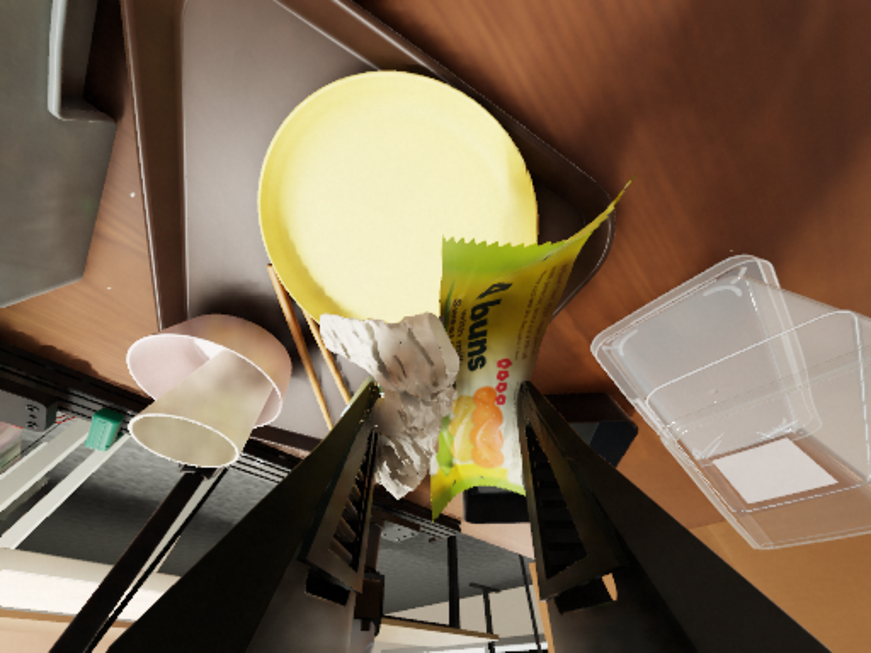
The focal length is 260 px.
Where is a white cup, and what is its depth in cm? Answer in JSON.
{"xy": [237, 397], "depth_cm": 21.6}
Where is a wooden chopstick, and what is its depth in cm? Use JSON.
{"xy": [291, 322], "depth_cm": 23.4}
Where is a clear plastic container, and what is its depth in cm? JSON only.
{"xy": [776, 471], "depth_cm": 31.7}
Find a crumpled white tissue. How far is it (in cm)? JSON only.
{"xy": [414, 363], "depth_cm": 7.3}
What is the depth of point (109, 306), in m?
0.241
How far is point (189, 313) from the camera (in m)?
0.239
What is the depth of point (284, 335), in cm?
25.3
